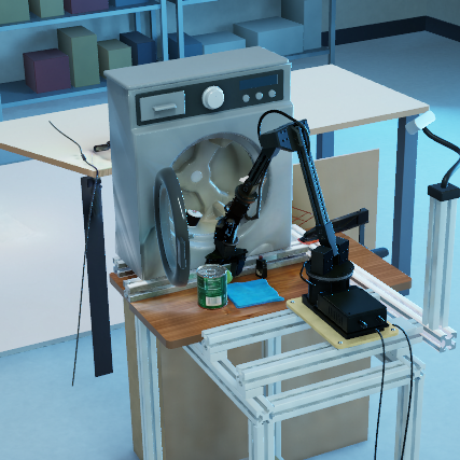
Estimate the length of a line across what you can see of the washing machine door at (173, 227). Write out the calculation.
Physical span ≈ 24.3 cm
Edges: (165, 167), (182, 286)
Span in pixels = √((182 − 165)² + (286 − 167)²) = 120 px
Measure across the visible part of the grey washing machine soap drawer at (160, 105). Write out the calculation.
Physical span ≈ 9.9 cm
Edges: (140, 109), (184, 102)
Span in pixels = √((184 − 140)² + (109 − 102)²) = 45 px
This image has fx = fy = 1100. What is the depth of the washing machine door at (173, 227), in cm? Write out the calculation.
Distance = focal length × physical span ÷ span in pixels = 1100 × 24.3 ÷ 120 = 222.8 cm
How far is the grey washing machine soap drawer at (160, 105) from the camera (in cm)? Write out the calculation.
Distance = focal length × physical span ÷ span in pixels = 1100 × 9.9 ÷ 45 = 242.0 cm
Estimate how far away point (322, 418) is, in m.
3.092
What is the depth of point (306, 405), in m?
2.125
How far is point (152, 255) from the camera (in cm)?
243.9
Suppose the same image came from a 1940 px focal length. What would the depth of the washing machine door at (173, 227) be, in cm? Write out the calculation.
Distance = focal length × physical span ÷ span in pixels = 1940 × 24.3 ÷ 120 = 392.9 cm
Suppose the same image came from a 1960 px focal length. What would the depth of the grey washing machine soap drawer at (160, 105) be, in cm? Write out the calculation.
Distance = focal length × physical span ÷ span in pixels = 1960 × 9.9 ÷ 45 = 431.2 cm
